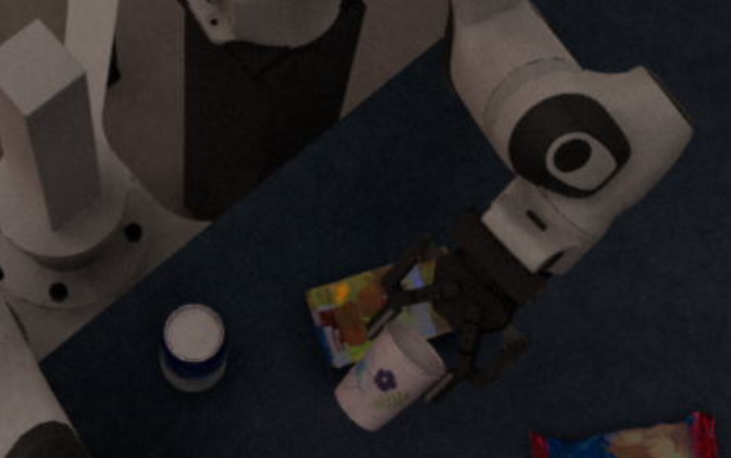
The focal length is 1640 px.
- I'm trying to tell which is farther from the camera, the paper cup at column 409, row 375 or pixel column 86, row 63.
- Pixel column 86, row 63 is further.
- Relative to pixel column 558, row 210, how far back does pixel column 228, row 242 sit?
- By about 0.3m.
- Is pixel column 654, row 387 nearer the camera than pixel column 122, row 155, or is it the reverse?
- Pixel column 654, row 387 is nearer.
